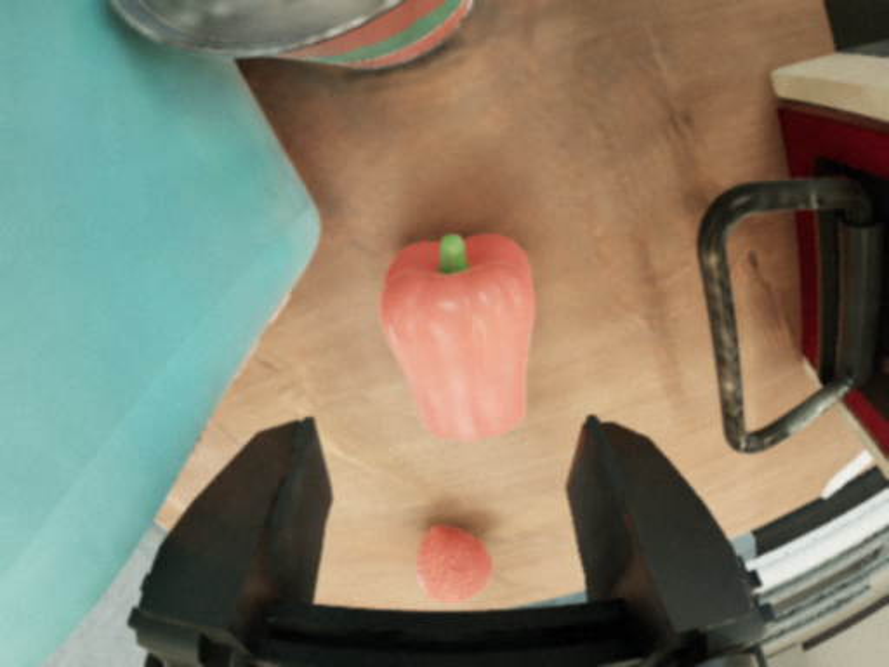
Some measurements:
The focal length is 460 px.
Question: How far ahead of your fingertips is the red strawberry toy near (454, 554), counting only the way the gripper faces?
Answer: ~4.8 centimetres

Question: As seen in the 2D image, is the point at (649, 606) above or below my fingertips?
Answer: Below

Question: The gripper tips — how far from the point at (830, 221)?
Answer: ~12.5 centimetres

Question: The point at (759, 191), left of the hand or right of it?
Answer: Right

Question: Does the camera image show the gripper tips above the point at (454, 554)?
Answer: Yes

